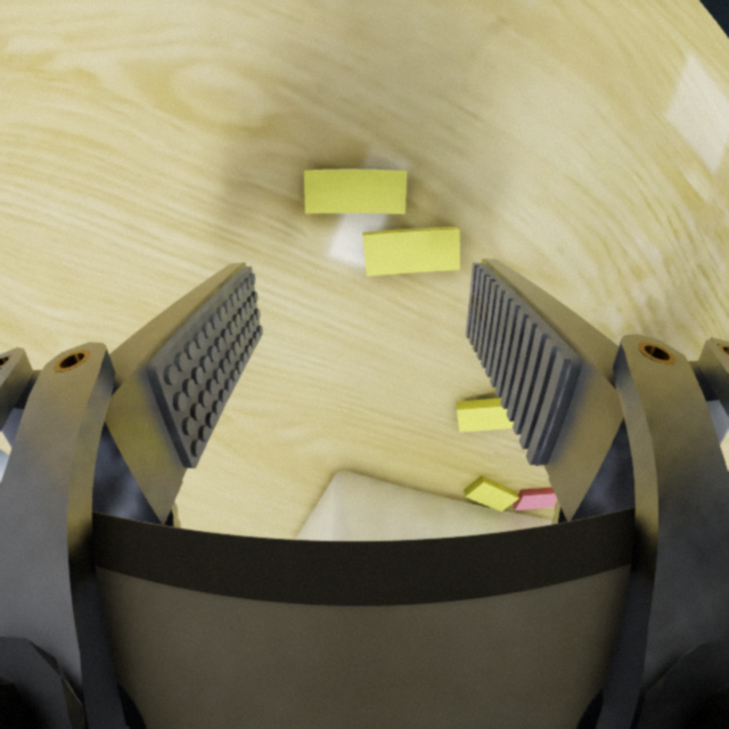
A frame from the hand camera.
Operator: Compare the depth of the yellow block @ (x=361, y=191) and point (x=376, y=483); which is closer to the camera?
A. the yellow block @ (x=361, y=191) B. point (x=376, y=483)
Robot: A
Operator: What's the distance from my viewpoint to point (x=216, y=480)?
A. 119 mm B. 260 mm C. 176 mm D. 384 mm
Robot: B
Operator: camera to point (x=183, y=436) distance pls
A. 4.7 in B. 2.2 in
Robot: B
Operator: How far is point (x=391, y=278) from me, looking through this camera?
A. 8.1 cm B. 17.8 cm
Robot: B
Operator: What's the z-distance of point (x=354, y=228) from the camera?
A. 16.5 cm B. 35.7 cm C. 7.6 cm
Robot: A
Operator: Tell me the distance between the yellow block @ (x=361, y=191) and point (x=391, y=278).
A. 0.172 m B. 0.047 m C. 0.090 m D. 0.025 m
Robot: B
